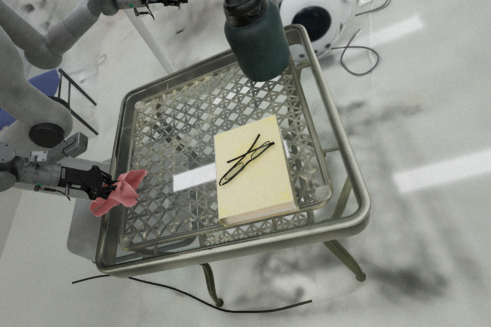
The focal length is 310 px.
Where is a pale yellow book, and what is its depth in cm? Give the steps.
Location: (241, 202)
Endpoints: (216, 178), (288, 162)
Apparent span = sqrt((288 - 216)^2 + (178 - 162)^2) = 74 px
True span ≈ 16.2 cm
Depth = focal length * true span / apparent span = 310 * 16.2 / 74 = 67.9 cm
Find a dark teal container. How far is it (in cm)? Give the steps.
Location: (261, 31)
Endpoints: (233, 52), (285, 33)
Apparent span = sqrt((285 - 233)^2 + (52 - 33)^2) = 55 px
True span ≈ 13.5 cm
Depth = focal length * true span / apparent span = 310 * 13.5 / 55 = 76.1 cm
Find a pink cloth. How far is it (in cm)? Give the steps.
Location: (128, 186)
Endpoints: (100, 215), (146, 171)
Apparent span = sqrt((146 - 100)^2 + (215 - 171)^2) = 64 px
True span ≈ 16.7 cm
Depth = focal length * true span / apparent span = 310 * 16.7 / 64 = 80.9 cm
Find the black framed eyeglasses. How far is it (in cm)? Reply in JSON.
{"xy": [236, 171], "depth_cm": 65.8}
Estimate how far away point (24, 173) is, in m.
0.663
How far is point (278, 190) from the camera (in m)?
0.608
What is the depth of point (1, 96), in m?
0.855
